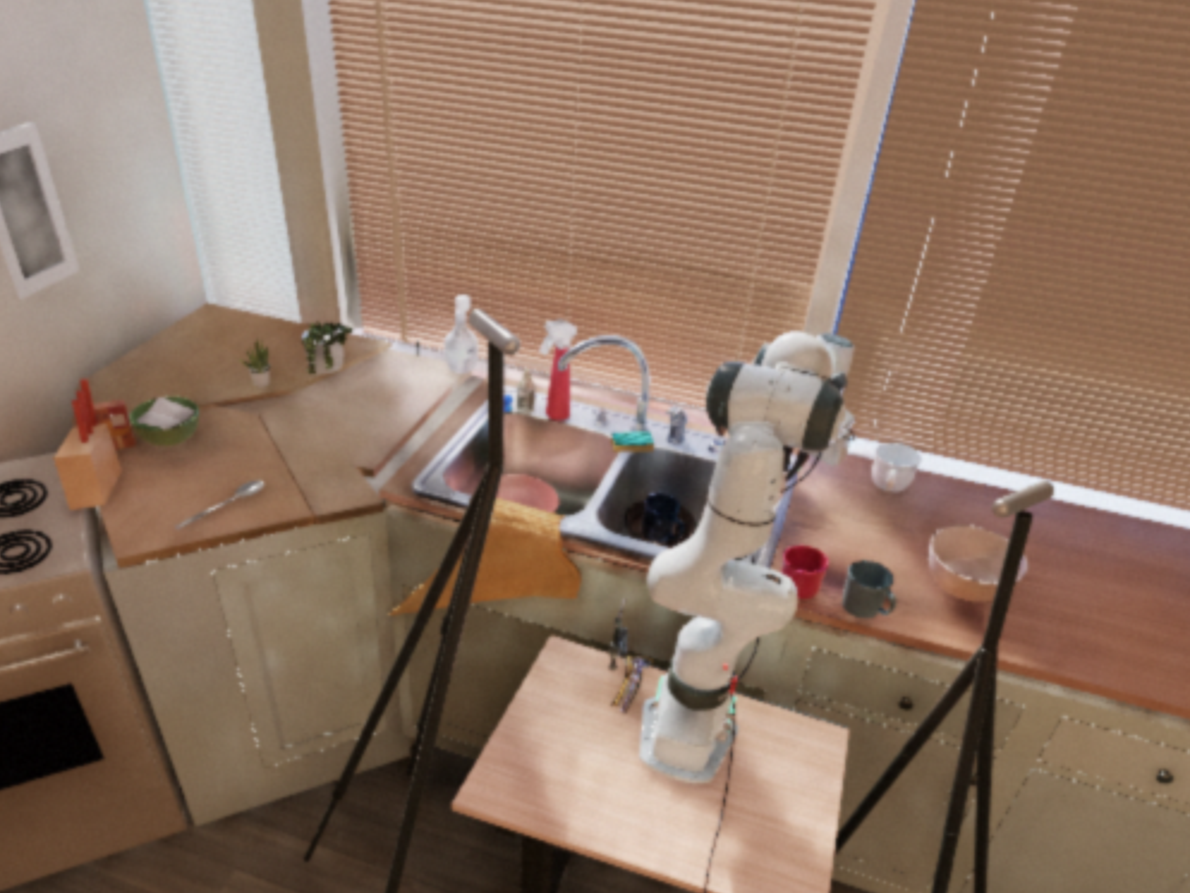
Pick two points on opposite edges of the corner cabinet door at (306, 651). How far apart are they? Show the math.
True size ≈ 34.5 cm
Edge pixels: (237, 669), (378, 634)
Apparent size = sqrt((378 - 237)^2 + (669 - 634)^2) = 145 px
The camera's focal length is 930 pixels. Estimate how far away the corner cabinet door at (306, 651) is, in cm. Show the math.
Distance from the camera = focal length * true size / apparent size = 930 * 34.5 / 145 = 221.3 cm
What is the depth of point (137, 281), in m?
2.498
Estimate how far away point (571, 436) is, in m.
2.388
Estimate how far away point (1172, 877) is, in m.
1.923
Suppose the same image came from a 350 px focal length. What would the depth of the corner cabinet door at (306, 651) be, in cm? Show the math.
Distance from the camera = focal length * true size / apparent size = 350 * 34.5 / 145 = 83.3 cm
